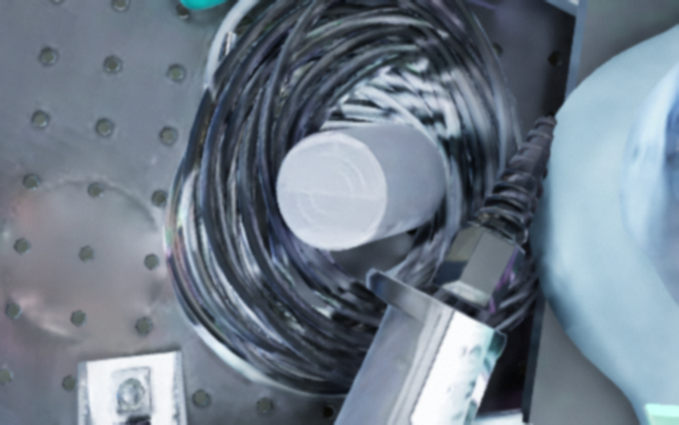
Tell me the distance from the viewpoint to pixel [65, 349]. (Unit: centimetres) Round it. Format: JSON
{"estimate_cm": 59}

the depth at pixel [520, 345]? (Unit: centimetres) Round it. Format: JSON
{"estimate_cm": 61}

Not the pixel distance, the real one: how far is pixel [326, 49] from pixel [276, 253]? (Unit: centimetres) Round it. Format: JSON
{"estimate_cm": 8}

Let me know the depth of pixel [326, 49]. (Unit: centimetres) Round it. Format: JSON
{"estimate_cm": 59}

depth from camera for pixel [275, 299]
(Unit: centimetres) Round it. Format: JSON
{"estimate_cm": 59}

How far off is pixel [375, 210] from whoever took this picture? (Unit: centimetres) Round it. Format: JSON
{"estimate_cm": 54}

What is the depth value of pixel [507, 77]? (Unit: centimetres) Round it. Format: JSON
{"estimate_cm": 62}

